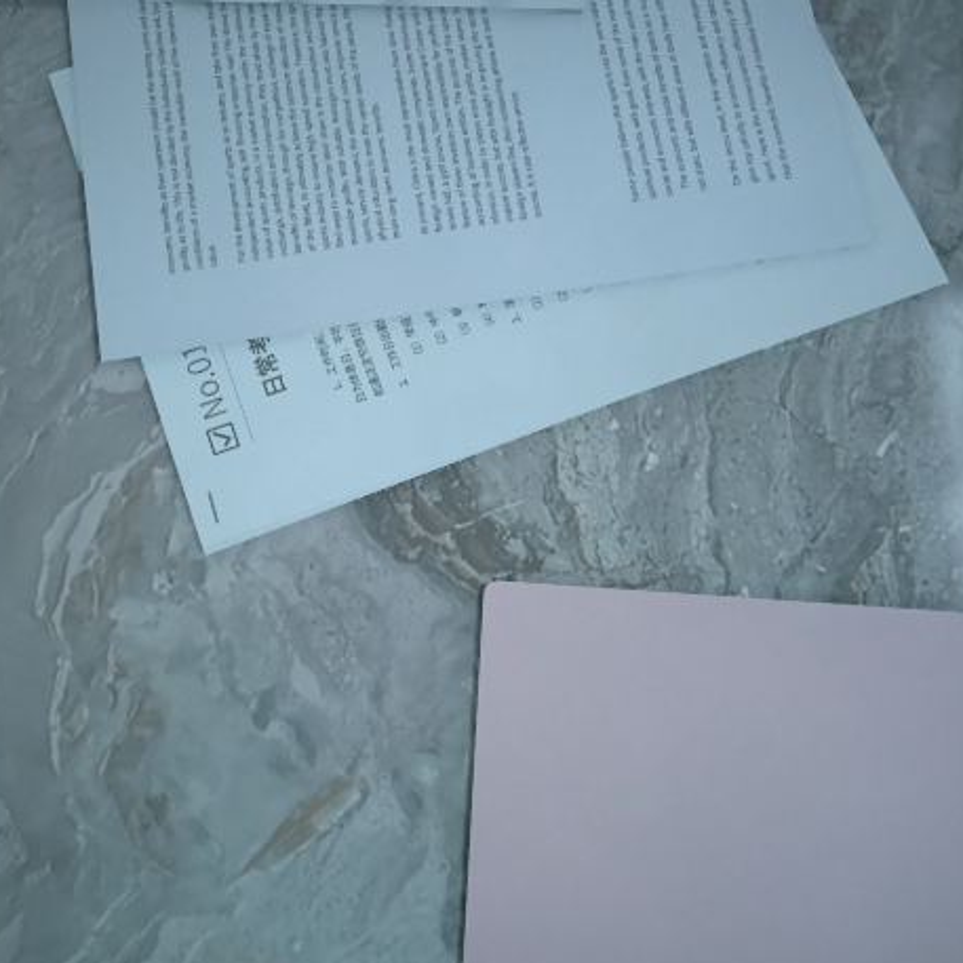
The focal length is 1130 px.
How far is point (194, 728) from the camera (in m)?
0.40
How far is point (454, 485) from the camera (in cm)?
42.0
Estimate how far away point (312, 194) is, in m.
0.44
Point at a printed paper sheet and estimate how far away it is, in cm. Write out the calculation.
Pixel: (317, 121)
Endpoints: (84, 181), (827, 66)
Apparent span = √((827 - 84)² + (181 - 66)²) = 752 px
True span ≈ 29.7 cm
Depth = focal length · true span / apparent span = 1130 · 29.7 / 752 = 44.6 cm
